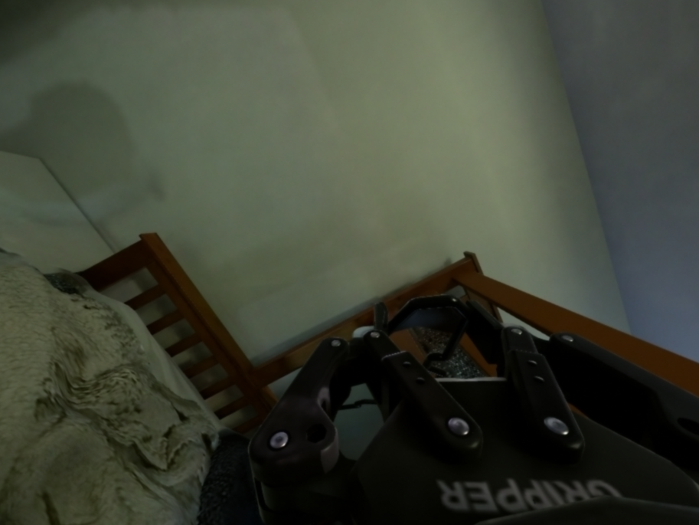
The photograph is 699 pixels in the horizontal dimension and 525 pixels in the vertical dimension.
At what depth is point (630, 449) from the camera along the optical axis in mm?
59

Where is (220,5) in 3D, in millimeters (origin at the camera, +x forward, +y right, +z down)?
(842, -398, -810)

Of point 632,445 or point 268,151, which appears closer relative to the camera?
point 632,445

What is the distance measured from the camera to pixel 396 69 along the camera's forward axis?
885 millimetres

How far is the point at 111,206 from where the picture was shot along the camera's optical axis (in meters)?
0.940

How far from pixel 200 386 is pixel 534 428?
4.287ft

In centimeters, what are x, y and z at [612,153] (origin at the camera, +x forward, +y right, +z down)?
(85.1, 96.2, -39.2)

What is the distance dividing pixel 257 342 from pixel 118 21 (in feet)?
3.774

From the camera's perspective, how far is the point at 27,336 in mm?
504

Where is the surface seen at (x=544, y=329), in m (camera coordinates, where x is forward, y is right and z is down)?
(0.459, 0.387, 0.133)

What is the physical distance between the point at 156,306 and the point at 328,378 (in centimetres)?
117.5

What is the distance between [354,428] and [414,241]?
907mm

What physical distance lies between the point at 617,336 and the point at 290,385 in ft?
1.774

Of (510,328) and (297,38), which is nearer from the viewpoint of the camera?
(510,328)

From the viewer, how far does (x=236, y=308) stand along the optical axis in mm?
1021

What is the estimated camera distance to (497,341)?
0.390ft

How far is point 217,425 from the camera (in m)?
0.872

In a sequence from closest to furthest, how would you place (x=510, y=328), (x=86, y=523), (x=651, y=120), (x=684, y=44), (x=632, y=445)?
(x=632, y=445) → (x=510, y=328) → (x=86, y=523) → (x=684, y=44) → (x=651, y=120)

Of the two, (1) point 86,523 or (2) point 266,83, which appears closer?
(1) point 86,523

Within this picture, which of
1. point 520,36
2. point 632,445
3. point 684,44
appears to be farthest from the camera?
point 520,36

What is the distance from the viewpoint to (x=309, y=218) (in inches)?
38.06

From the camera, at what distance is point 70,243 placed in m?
0.839

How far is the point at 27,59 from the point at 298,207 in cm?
91.1
